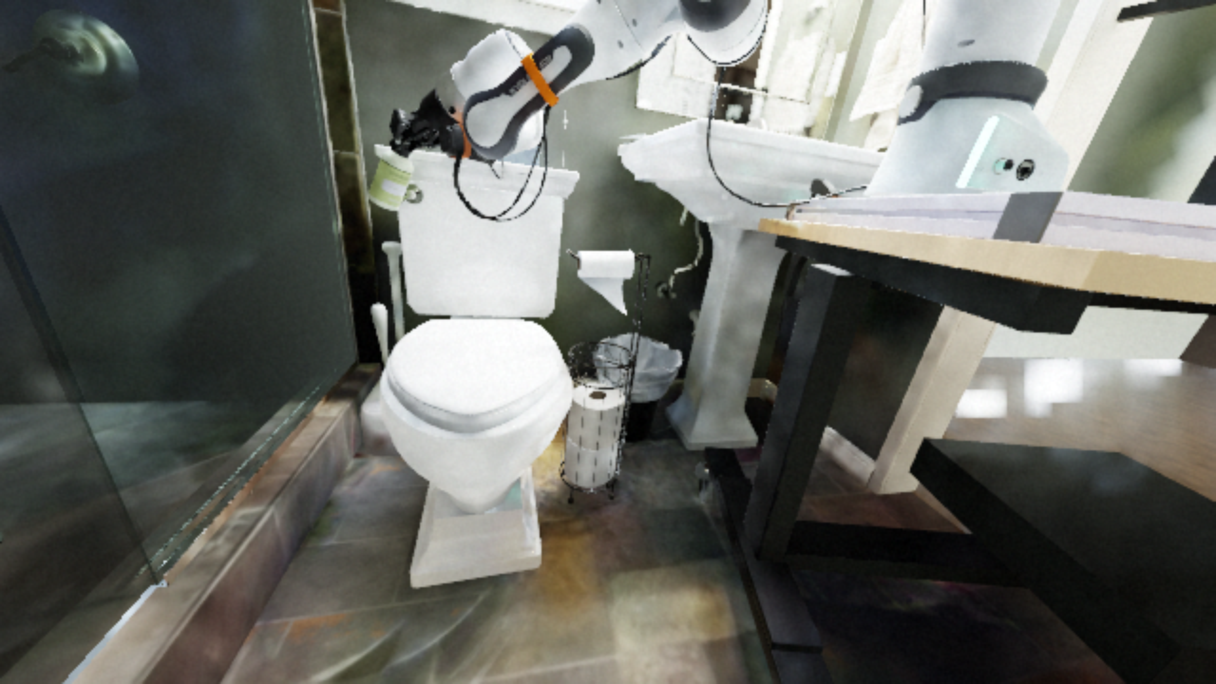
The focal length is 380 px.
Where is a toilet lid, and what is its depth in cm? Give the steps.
Location: (477, 361)
Edges: (389, 367), (556, 367)
Apparent size = 556 − 389 = 167 px
Physical size ≈ 29.3 cm
Distance = focal length × physical size / apparent size = 380 × 29.3 / 167 = 66.7 cm
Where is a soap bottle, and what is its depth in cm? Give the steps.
Location: (382, 190)
Edges: (381, 207), (403, 146)
Apparent size = √((403 − 381)² + (207 − 146)²) = 65 px
Physical size ≈ 13.6 cm
Distance = focal length × physical size / apparent size = 380 × 13.6 / 65 = 79.5 cm
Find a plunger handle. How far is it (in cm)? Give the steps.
Location: (388, 249)
Edges: (391, 241), (404, 329)
Apparent size = √((404 − 391)² + (329 − 241)²) = 89 px
Physical size ≈ 25.3 cm
Distance = focal length × physical size / apparent size = 380 × 25.3 / 89 = 108.0 cm
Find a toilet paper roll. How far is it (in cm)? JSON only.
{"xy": [572, 464], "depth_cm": 94.9}
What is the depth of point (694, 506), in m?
1.009
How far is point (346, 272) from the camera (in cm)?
111.1
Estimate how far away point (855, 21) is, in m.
1.172
